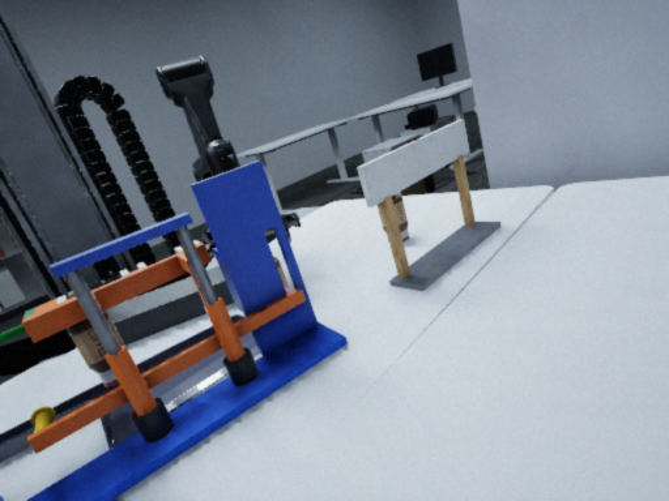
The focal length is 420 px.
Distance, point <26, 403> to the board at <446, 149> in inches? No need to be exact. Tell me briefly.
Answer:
28 in
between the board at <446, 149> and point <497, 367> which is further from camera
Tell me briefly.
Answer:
That's the board at <446, 149>.
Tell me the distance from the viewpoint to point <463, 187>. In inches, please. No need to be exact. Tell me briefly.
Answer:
The depth is 27 in.
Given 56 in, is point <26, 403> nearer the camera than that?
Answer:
Yes.
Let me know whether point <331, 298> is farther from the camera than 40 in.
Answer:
No.
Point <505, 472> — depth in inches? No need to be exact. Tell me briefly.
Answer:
Point <505, 472> sits about 11 in away.
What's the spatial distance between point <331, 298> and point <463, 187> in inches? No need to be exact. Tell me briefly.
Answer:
I get 11 in.
